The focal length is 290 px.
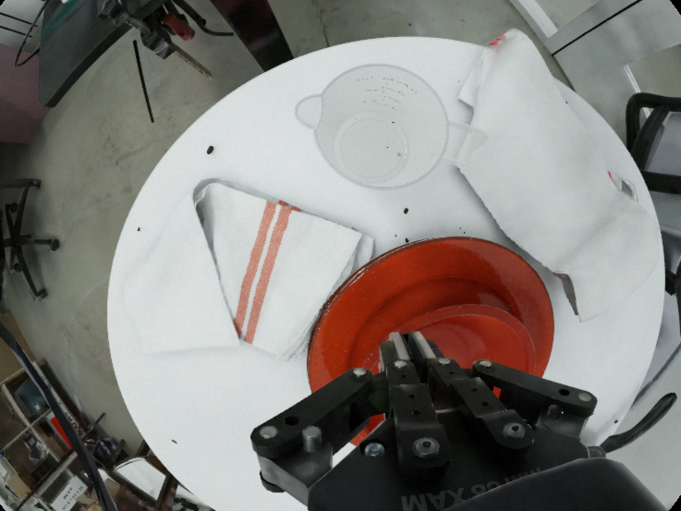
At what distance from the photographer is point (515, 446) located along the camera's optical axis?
5.3 cm

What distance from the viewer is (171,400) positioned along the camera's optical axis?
0.312 m

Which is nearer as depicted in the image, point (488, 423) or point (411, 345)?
point (488, 423)

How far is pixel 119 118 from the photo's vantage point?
0.933m

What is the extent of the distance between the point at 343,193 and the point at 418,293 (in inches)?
4.41

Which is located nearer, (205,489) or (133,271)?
(133,271)

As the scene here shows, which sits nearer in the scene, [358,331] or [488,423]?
[488,423]

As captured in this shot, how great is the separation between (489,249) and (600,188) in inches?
5.93

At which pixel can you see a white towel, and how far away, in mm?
(232,254), 252 mm

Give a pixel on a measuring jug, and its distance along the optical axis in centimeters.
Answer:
[411,107], 19.4 centimeters

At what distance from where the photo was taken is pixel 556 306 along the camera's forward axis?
10.53 inches

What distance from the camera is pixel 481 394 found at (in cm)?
8.3

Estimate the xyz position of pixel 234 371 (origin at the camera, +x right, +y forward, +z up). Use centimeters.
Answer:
(-12.0, 29.5, -13.1)

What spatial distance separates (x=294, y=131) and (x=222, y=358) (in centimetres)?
25.0

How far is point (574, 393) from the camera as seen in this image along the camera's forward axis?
7.6cm

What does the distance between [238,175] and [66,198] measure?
1.560m

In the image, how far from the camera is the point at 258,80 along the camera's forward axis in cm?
23.5

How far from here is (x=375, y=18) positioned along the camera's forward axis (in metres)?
0.840

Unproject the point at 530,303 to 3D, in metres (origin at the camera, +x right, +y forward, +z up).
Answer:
(0.187, 0.238, -0.047)
